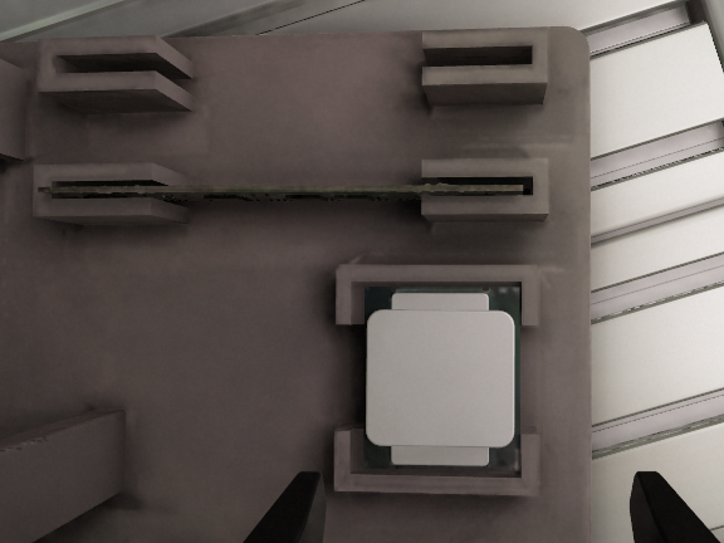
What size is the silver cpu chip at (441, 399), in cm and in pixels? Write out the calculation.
Physical span: about 5.2 cm
Edge pixels: (441, 286), (441, 469)
Span in the image = 469 - 286 = 183 px
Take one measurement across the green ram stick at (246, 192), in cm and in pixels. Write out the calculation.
Physical span: about 13.2 cm
Edge pixels: (55, 194), (522, 190)
Span in the image = sqrt((522 - 55)^2 + (194 - 190)^2) = 467 px
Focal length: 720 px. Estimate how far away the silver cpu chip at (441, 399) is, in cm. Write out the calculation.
Distance from the camera = focal length * physical span / span in the image = 720 * 5.2 / 183 = 20.5 cm
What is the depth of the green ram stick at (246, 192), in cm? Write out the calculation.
Distance from the camera = focal length * physical span / span in the image = 720 * 13.2 / 467 = 20.4 cm
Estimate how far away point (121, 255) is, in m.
0.226
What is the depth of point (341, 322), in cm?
20.7
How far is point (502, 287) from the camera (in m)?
0.206
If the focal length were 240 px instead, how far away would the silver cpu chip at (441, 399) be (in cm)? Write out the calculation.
Distance from the camera = focal length * physical span / span in the image = 240 * 5.2 / 183 = 6.8 cm
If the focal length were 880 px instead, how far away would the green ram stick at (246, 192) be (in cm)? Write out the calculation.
Distance from the camera = focal length * physical span / span in the image = 880 * 13.2 / 467 = 24.9 cm
